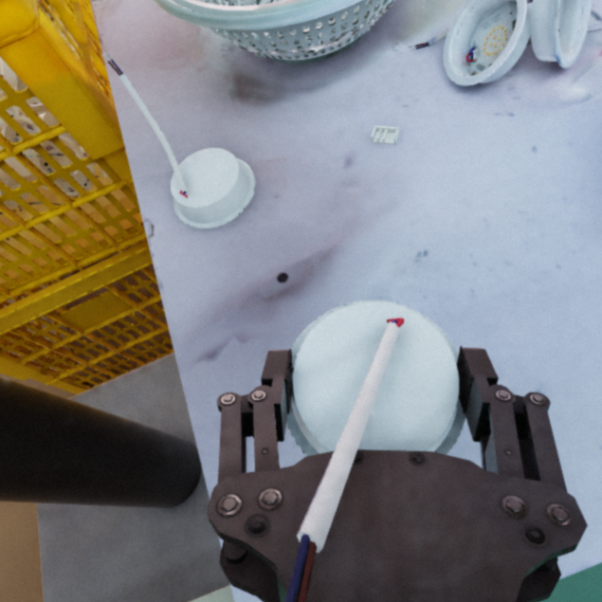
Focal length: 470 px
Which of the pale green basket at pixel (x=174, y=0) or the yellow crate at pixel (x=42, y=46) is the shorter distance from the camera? The pale green basket is in front.
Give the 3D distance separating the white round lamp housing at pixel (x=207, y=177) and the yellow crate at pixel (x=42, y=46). Best guess: 13.8 in.
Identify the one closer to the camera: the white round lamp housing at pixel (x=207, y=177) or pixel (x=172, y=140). The white round lamp housing at pixel (x=207, y=177) is nearer the lens.
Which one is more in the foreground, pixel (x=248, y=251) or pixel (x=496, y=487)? Pixel (x=496, y=487) is nearer the lens.
